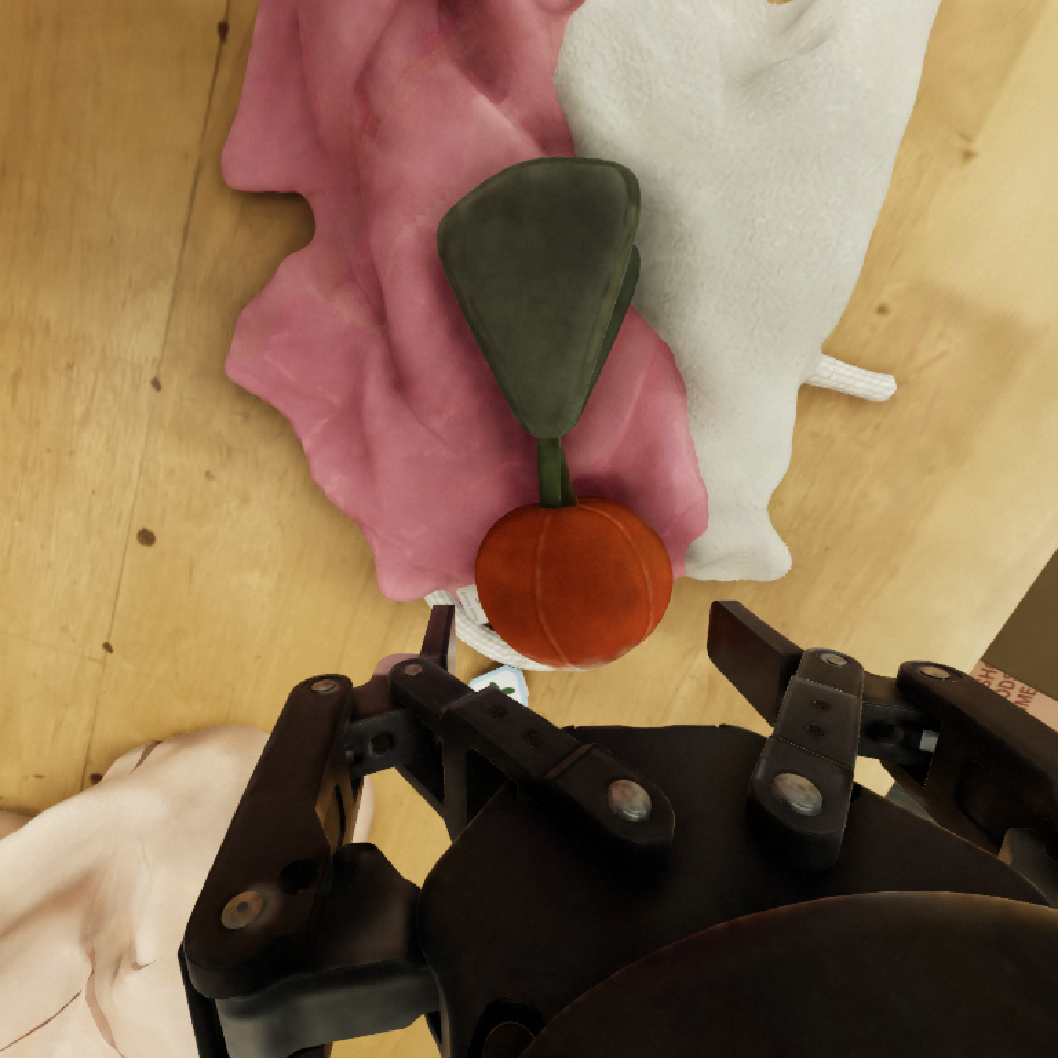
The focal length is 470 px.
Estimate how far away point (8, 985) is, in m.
0.188
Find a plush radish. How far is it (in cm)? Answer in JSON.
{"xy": [558, 561], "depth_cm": 17.2}
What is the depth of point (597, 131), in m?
0.145
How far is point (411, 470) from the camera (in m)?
0.193
